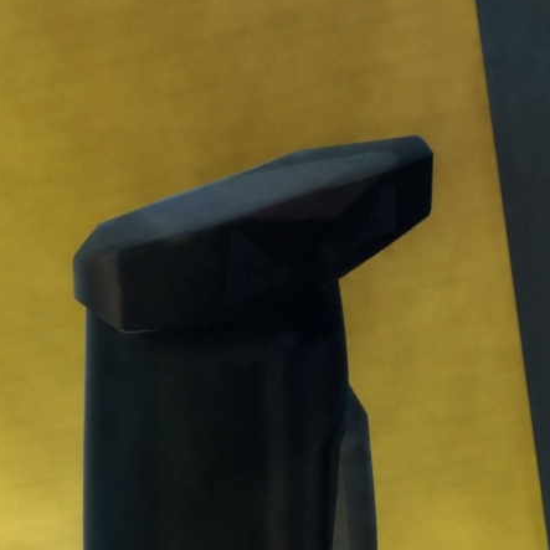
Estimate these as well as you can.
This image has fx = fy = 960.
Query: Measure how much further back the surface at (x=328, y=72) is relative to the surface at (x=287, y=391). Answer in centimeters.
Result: 9.7 centimetres
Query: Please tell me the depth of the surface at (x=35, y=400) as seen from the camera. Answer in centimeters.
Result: 26.7 centimetres
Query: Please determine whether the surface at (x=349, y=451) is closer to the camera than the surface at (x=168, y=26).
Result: yes
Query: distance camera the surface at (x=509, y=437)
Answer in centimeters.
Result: 27.2 centimetres
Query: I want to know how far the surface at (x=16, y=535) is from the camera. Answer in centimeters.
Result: 27.8 centimetres
